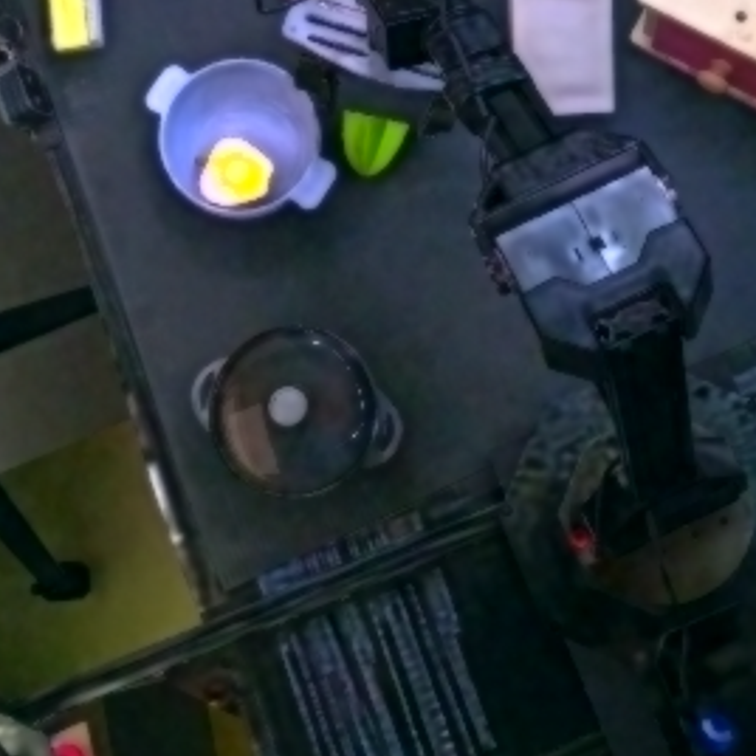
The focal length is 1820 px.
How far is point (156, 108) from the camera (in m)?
1.359
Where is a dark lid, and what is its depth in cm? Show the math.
Position in the image: (260, 421)
Edge pixels: (232, 473), (355, 351)
Size in the image = sqrt((355 - 232)^2 + (473 - 351)^2) = 173 px
Real size: about 12.0 cm
Distance = focal length * real size / size in the image = 1820 * 12.0 / 173 = 126.2 cm
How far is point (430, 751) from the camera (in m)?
1.283
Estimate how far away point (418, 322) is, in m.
1.360
